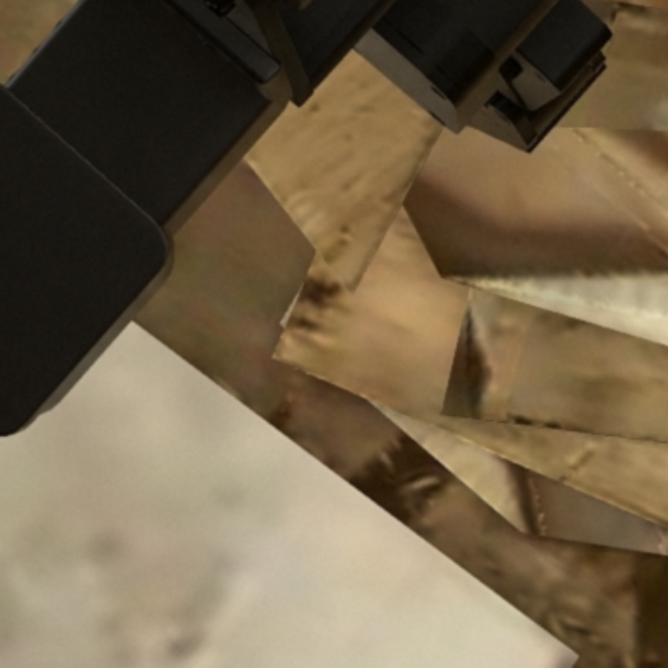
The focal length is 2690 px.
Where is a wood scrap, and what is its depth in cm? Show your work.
Location: (657, 395)
Endpoints: (598, 434), (622, 332)
Apparent size = sqrt((622 - 598)**2 + (434 - 332)**2) = 105 px
Physical size ~ 2.6 cm
Distance = focal length * physical size / apparent size = 2690 * 2.6 / 105 = 66.6 cm
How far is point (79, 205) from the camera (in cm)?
45.5
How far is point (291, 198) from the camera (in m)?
0.623
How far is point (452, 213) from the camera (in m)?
0.667
